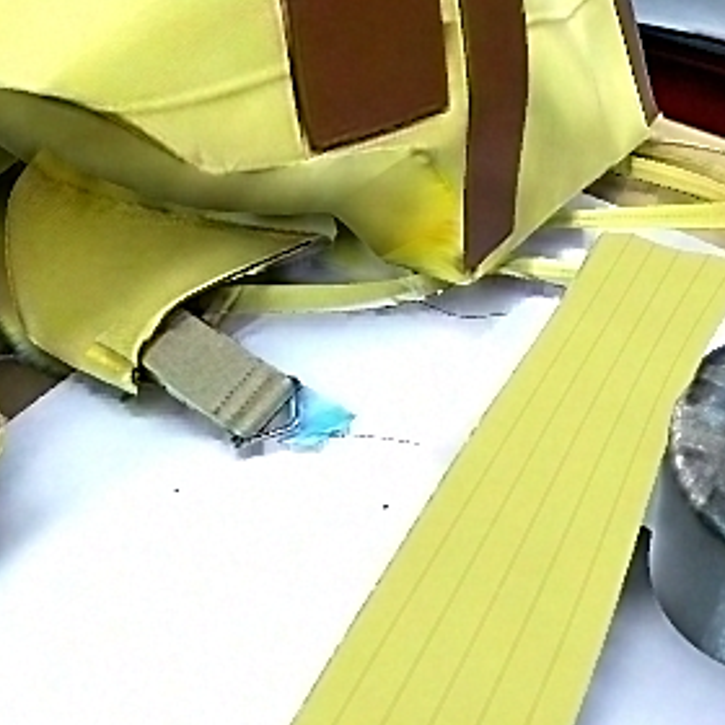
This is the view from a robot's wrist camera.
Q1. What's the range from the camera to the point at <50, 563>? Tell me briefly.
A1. About 28.2 centimeters from the camera.

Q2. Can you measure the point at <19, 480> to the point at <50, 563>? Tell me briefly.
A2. Best guess: 5.2 centimeters.

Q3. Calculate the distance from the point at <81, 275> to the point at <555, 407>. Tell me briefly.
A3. They're about 23.6 centimeters apart.

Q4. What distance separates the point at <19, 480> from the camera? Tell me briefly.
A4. Depth: 31.8 centimeters.

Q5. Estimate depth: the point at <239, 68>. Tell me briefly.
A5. That's 28.9 centimeters.

